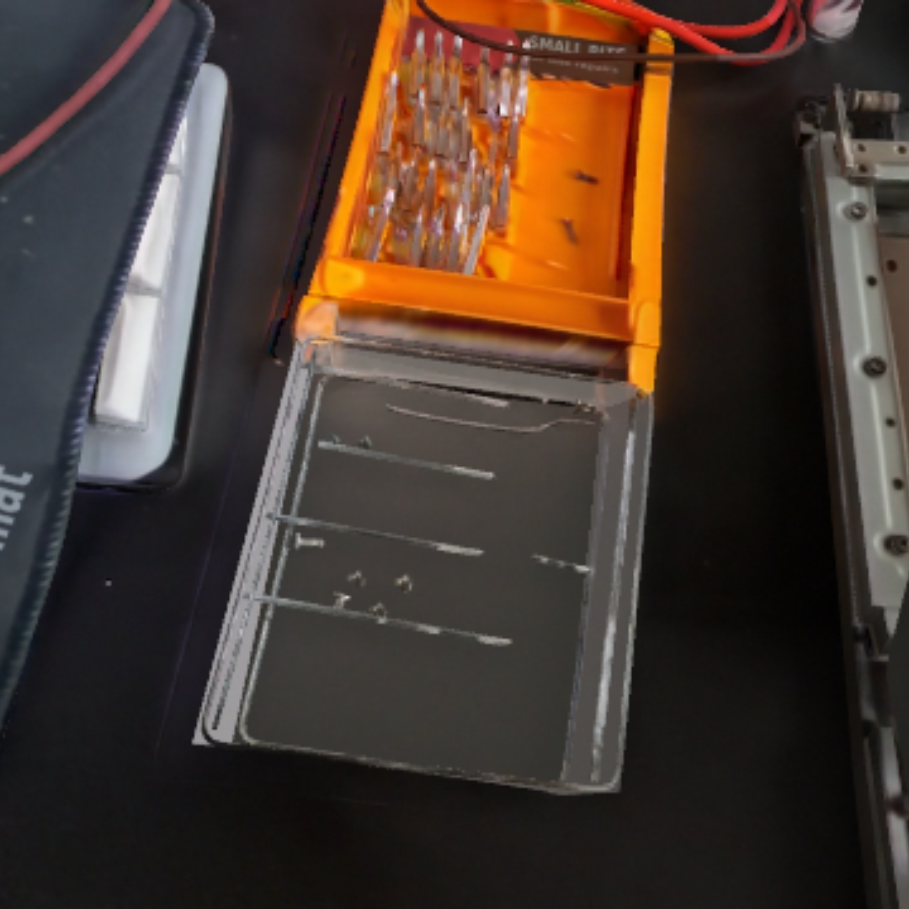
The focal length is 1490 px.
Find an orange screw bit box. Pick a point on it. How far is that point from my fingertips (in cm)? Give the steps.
Where the fingertips would meet: pixel (315, 614), depth ≈ 11.4 cm
Orange screw bit box: pixel (516, 208), depth ≈ 42.1 cm
Forward = object depth - fingertip depth = 42.1 - 11.4 = 30.7 cm
Right of the fingertips ≈ 3.7 cm
Down from the fingertips ≈ -8.2 cm
Distance = sqrt(forward^2 + right^2 + down^2) = sqrt(30.7^2 + 3.7^2 + (-8.2)^2) = 32.0 cm
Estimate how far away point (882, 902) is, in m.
0.311
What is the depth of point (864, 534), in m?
0.350
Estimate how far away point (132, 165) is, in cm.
39.4
